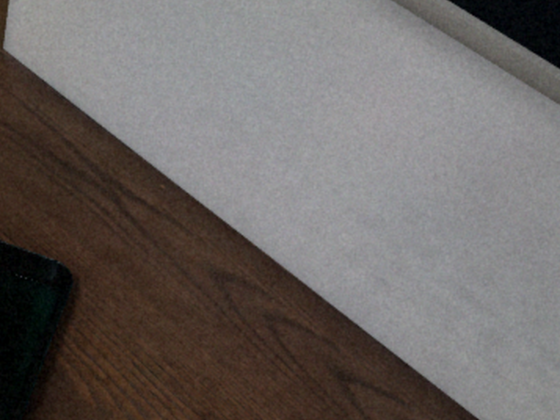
Operator: Which is closest to the camera between the spot at [115, 409] and the spot at [174, 264]?
Robot: The spot at [115, 409].
Operator: Need the closer of the spot at [482, 414] and the spot at [234, 392] to the camera.
Robot: The spot at [234, 392].
Operator: Find the distance between the spot at [468, 281] and the camera. Use centimeters.
Robot: 64.6cm.
Operator: How much distance separates the camera from the spot at [319, 166]? Use centimeters.
Robot: 64.9cm.
Operator: Say how far the spot at [482, 414] is from the spot at [115, 409]. Use centimeters.
Robot: 50.2cm.
Operator: Say the depth of the spot at [308, 168]. Use centimeters.
Robot: 65.5cm.
